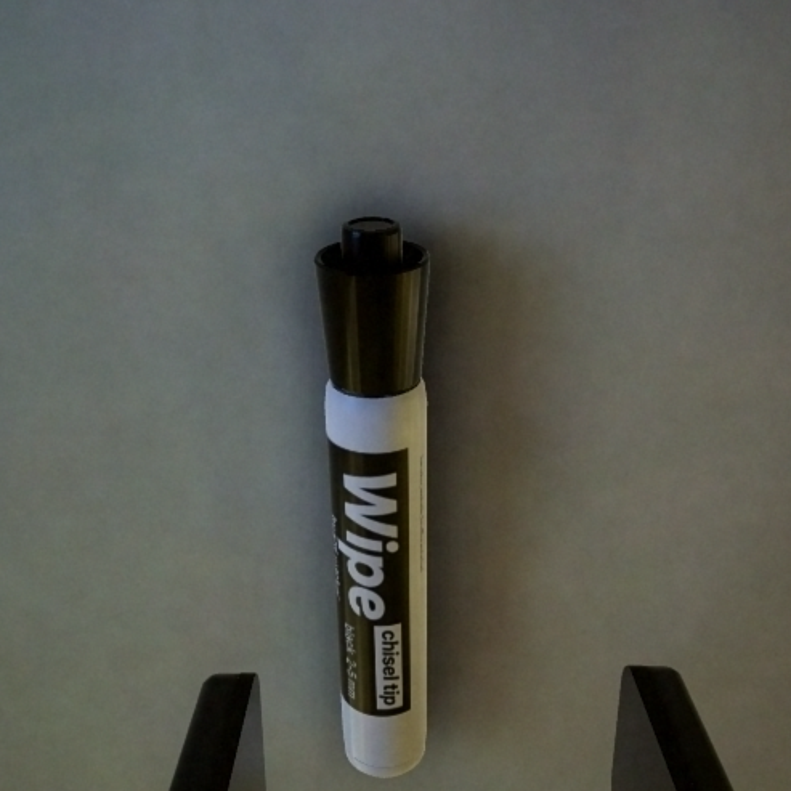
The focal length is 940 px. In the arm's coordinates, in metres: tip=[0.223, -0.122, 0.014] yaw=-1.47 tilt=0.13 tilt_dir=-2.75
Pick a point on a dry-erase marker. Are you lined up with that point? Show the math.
Dry-erase marker: pixel (392, 475)
Going straight down, the gripper lands at: (412, 478)
Offset right in the image ≈ -0.004 m
Offset up in the image ≈ 0.001 m
Image right, in the arm's axes = (cos(yaw), sin(yaw)) = (cos(-1.47), sin(-1.47)) = (0.101, -0.995)
Image up, in the arm's axes = (-sin(yaw), cos(yaw)) = (0.995, 0.101)
Move = offset right × image right + offset up × image up = -0.004 × (0.101, -0.995) + 0.001 × (0.995, 0.101) = (0.001, 0.004) m
Goal = tip + move = (0.223, -0.122) + (0.001, 0.004) = (0.224, -0.118) m
Length of the move = √(0.001² + 0.004²) = 0.004 m
Lined up (within 0.02 m)? 0.004 < 0.02, so yes
